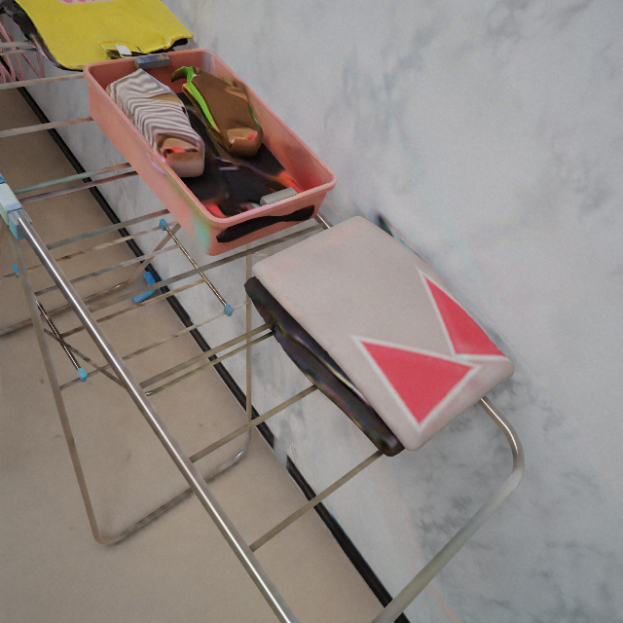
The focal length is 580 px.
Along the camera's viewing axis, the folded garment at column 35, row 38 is 1043mm out.
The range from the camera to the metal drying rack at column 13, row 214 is 811mm.
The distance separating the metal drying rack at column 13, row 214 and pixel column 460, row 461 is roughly 871mm.
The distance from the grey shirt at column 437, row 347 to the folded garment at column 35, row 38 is 898mm.
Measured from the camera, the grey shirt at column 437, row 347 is 838mm away.
